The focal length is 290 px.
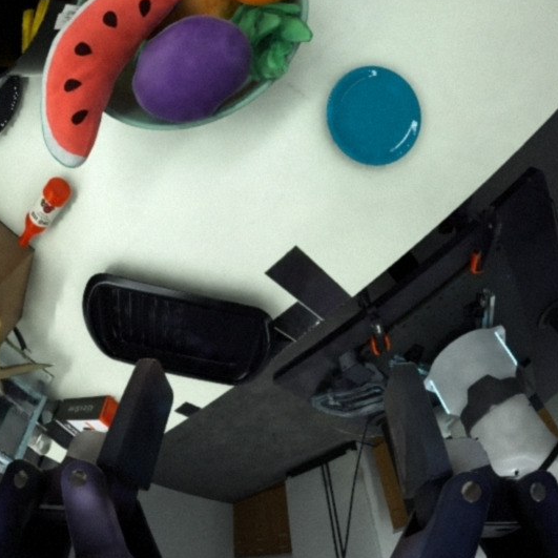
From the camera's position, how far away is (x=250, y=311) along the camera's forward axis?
32.8 centimetres

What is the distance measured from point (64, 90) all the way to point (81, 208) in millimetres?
197

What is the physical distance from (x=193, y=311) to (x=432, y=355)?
436 mm

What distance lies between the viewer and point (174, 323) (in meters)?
0.37

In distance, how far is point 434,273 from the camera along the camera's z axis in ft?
1.33

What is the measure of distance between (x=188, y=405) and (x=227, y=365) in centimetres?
15.1

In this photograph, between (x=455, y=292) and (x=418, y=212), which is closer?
(x=418, y=212)

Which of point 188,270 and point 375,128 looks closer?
point 375,128

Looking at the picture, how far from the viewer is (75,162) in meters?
0.14

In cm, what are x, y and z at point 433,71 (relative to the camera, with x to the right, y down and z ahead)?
(15.4, -20.9, 21.5)

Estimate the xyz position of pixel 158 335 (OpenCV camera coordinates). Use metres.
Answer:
(-0.168, 0.079, 0.380)

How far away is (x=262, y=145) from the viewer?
0.850 feet

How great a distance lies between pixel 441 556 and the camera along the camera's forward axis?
0.03 m

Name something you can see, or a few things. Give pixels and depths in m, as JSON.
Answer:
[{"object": "blue plate", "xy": [368, 129], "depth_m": 0.246}, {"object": "black ribbed tray", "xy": [228, 339], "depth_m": 0.389}, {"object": "plush watermelon slice", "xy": [89, 37], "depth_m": 0.096}, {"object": "purple plush eggplant", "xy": [165, 85], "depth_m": 0.124}, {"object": "black saucepan", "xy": [35, 63], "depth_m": 0.139}]

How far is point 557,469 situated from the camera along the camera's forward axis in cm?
19.1

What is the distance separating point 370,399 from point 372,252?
34.1 centimetres

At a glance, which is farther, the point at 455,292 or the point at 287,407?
the point at 287,407

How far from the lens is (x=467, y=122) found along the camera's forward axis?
0.24m
